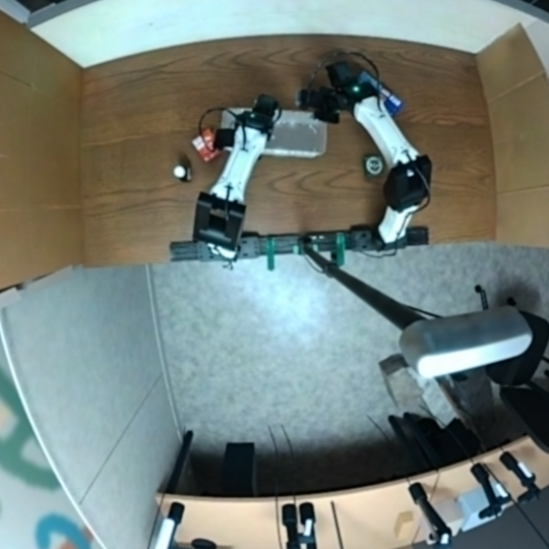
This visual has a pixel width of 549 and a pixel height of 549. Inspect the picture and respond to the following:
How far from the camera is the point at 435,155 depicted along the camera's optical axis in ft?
3.249

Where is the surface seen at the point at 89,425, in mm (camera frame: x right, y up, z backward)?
(-687, -579, -953)

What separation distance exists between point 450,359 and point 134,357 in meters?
1.573

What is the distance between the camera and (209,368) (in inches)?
75.58

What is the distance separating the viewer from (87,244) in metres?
1.026

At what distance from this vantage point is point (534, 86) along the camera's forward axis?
0.681 metres

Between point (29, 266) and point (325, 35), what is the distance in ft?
4.096

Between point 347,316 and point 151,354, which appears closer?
point 151,354

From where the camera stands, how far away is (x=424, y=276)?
72.28 inches

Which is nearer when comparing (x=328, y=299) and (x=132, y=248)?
(x=132, y=248)

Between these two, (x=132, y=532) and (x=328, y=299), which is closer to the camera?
(x=132, y=532)

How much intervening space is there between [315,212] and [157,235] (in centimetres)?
54.5

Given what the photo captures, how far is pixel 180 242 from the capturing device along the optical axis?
103.3 cm

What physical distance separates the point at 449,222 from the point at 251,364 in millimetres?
1404

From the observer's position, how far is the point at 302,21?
0.820 metres

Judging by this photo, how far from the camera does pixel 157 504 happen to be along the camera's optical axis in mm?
1349

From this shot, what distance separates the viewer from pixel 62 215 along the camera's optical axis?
88.3 cm

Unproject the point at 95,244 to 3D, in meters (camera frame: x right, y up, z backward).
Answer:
(-0.660, 0.103, -1.027)

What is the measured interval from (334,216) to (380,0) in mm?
746

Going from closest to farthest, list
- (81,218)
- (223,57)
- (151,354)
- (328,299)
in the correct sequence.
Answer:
(223,57) → (81,218) → (151,354) → (328,299)

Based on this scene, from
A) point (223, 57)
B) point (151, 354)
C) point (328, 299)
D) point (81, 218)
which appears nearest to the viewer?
point (223, 57)

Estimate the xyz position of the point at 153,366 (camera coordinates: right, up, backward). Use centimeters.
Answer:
(-69.5, -53.6, -167.4)

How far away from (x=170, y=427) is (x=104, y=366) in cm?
89.7
